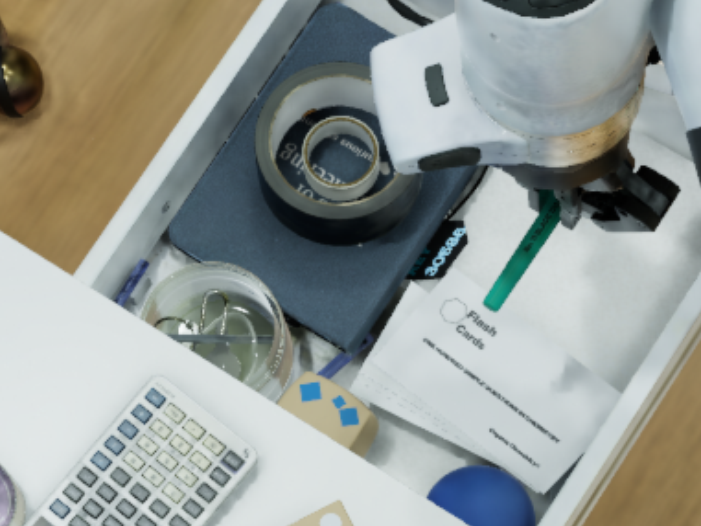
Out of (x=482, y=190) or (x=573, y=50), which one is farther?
(x=482, y=190)

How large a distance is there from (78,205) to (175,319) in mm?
590

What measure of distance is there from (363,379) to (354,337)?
0.031 metres

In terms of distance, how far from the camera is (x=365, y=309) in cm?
188.4

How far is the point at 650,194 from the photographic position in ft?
5.396

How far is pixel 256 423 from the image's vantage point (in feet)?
5.368

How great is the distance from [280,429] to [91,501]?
0.102 metres

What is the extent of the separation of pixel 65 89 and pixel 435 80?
0.982m

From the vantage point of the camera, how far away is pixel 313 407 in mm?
1838

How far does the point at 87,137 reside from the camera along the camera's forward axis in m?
2.480

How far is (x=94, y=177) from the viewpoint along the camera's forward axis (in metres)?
2.469

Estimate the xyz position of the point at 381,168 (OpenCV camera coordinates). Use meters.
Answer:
(0.018, -0.056, 1.909)

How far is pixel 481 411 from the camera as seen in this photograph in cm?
184.9

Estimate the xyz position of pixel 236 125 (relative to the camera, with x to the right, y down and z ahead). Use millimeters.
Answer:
(-69, -82, 1953)

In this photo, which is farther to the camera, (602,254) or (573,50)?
(602,254)

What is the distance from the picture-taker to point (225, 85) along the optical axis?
6.227ft

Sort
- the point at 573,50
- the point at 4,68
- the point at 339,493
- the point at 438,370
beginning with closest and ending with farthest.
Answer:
the point at 573,50, the point at 339,493, the point at 438,370, the point at 4,68
